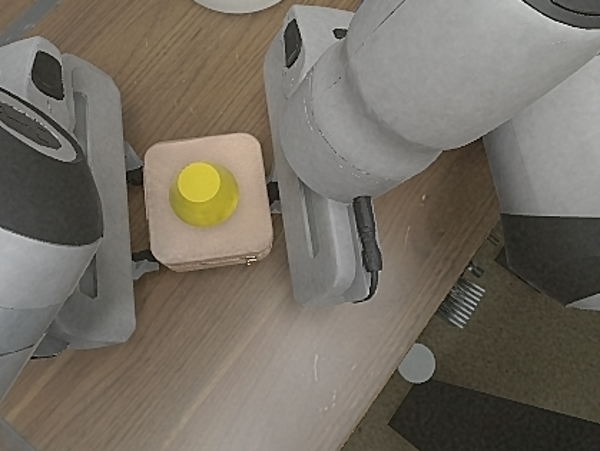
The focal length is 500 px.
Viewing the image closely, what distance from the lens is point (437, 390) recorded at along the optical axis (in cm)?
106.8

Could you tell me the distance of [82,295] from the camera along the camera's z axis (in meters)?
0.311

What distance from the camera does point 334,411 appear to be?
0.410m

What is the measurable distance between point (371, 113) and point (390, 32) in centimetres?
4.0

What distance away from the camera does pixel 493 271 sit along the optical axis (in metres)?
1.322

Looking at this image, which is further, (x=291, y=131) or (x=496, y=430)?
(x=496, y=430)

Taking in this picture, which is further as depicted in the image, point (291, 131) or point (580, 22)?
point (291, 131)

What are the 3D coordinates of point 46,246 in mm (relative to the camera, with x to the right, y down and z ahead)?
(-82, 7, 165)

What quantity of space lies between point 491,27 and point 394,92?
0.163 feet

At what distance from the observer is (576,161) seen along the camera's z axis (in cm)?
22.5

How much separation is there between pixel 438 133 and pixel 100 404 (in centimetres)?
33.9

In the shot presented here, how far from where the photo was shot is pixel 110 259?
34.2cm

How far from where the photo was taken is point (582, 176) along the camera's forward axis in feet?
0.733

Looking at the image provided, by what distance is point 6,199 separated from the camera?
0.155 metres

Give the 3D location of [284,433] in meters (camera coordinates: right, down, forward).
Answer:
(-0.012, 0.163, 0.405)

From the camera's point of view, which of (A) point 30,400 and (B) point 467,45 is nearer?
(B) point 467,45

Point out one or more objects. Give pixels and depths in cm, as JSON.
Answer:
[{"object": "pink box", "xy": [251, 241], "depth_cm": 38.6}, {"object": "yellow cup", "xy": [206, 183], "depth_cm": 36.1}]

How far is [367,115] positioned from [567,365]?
1289 mm
